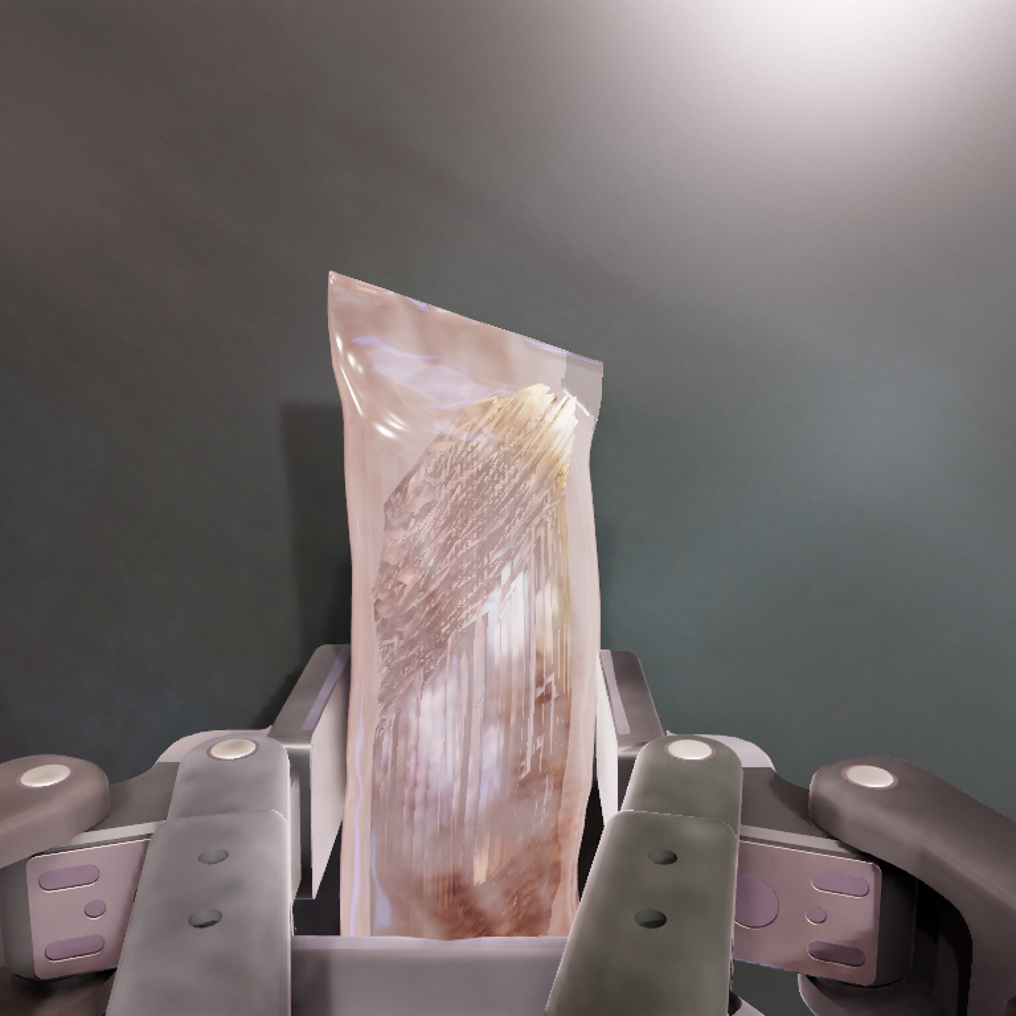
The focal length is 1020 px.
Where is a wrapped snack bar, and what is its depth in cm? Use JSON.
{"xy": [508, 450], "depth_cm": 14.0}
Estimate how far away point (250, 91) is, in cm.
16.7
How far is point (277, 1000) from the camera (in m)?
0.07
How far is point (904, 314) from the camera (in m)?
0.18
